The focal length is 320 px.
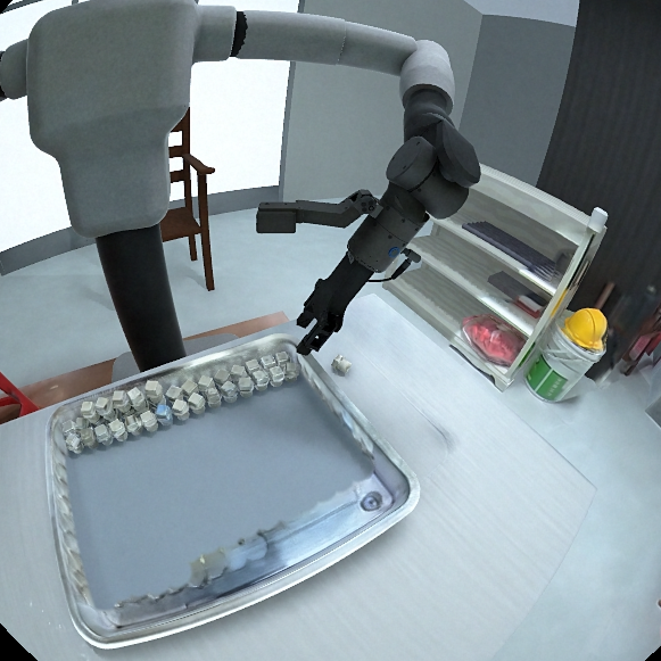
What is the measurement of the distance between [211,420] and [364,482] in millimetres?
232

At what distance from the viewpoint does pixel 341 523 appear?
1.077ft

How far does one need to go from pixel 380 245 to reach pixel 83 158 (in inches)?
17.22

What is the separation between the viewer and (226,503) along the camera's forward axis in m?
0.334

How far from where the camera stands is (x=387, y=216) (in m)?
0.313

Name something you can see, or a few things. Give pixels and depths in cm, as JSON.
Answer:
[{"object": "wooden armchair", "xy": [170, 225], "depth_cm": 144.0}, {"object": "yellow helmet", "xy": [594, 327], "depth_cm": 107.1}]

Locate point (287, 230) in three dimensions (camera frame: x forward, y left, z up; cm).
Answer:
(31.3, 4.5, 10.3)

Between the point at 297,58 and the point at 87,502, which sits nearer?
the point at 87,502

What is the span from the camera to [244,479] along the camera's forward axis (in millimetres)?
362

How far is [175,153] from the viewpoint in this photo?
1.418m

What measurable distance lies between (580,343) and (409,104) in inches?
52.76

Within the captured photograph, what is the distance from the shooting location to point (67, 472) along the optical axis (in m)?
0.300

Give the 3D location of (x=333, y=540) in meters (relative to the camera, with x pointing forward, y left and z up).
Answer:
(0.309, -0.002, -0.243)

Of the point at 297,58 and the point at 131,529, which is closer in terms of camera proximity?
the point at 131,529

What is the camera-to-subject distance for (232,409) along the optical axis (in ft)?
1.460

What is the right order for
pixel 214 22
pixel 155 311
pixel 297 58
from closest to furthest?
pixel 214 22, pixel 297 58, pixel 155 311

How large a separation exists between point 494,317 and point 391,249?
1.410 metres

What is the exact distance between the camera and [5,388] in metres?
0.697
